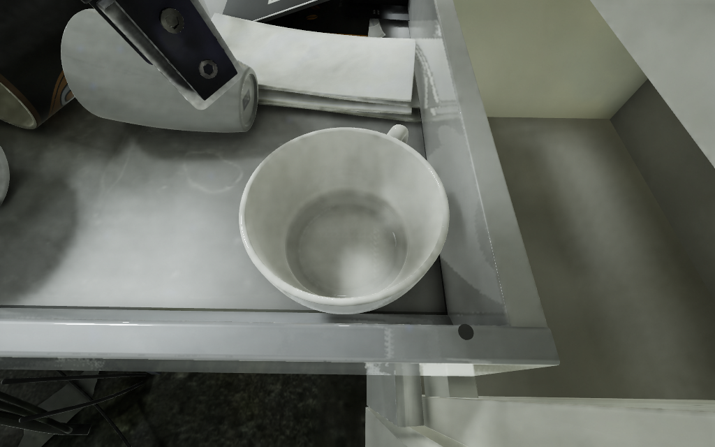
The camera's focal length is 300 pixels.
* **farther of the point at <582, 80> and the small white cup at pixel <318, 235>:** the point at <582, 80>
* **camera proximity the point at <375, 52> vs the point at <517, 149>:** the point at <375, 52>
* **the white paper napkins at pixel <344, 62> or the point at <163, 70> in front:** the point at <163, 70>
